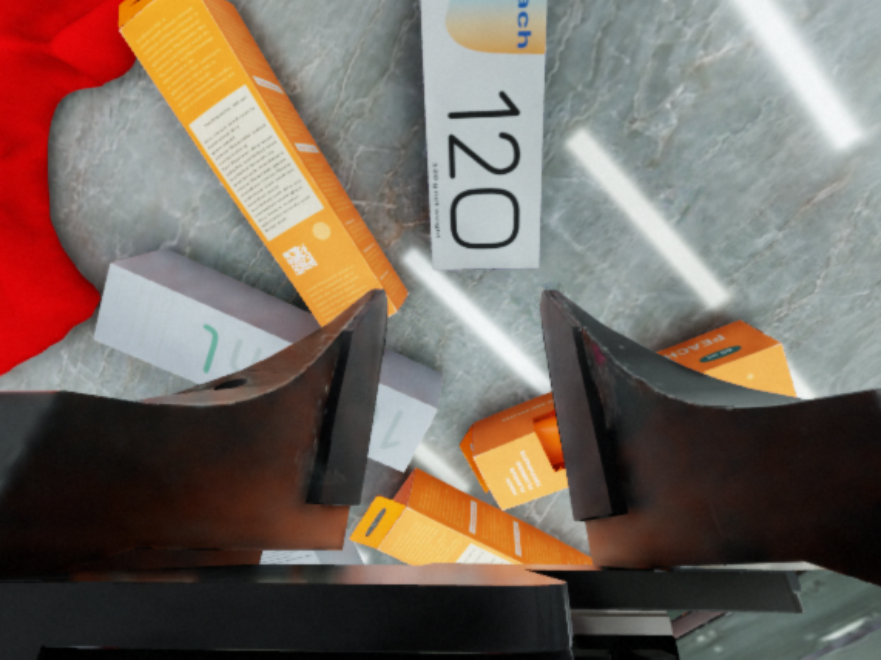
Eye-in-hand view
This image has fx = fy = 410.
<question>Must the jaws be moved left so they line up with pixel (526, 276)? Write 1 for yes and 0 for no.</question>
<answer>0</answer>
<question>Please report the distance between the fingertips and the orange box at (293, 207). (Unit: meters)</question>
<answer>0.093</answer>
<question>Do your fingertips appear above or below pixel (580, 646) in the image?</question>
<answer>above</answer>
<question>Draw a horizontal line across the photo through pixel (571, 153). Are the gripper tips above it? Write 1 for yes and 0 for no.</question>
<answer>0</answer>
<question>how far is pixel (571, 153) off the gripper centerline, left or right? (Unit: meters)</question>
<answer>right: 0.054</answer>
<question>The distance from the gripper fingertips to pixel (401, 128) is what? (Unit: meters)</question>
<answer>0.103</answer>
